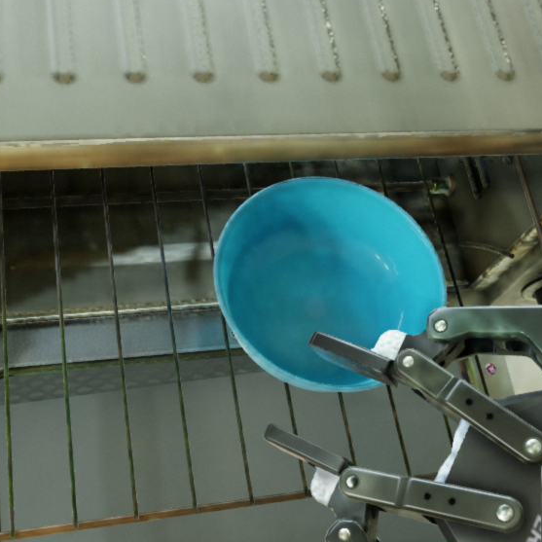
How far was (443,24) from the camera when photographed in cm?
38.0

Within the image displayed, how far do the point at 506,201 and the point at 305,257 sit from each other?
14.4 cm

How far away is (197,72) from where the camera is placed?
0.339m

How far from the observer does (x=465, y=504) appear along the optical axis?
10.81 inches

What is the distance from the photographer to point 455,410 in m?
0.290

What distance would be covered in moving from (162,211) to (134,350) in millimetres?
99

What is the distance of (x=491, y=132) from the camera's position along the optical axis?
359mm

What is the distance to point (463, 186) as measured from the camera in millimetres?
541

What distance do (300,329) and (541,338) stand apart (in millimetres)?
146

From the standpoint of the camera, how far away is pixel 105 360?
18.45 inches

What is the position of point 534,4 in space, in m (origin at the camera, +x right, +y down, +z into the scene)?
(0.130, -0.132, 0.397)

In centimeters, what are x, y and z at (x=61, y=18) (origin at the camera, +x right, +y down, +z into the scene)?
(-8.8, -10.5, 33.7)

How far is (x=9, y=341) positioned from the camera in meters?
0.461

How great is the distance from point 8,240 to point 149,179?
10.0cm

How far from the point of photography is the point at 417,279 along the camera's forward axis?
41.4 cm

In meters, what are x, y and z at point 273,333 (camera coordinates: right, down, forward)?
(0.001, 0.032, 0.407)
